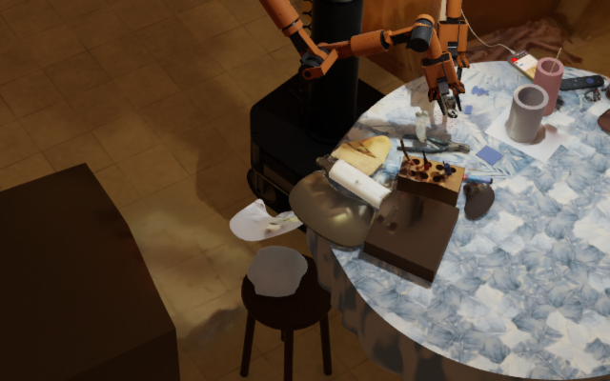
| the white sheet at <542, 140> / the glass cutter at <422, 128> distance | 0.4 metres. |
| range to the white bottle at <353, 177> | 3.6 metres. |
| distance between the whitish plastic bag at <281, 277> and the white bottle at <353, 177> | 0.4 metres. |
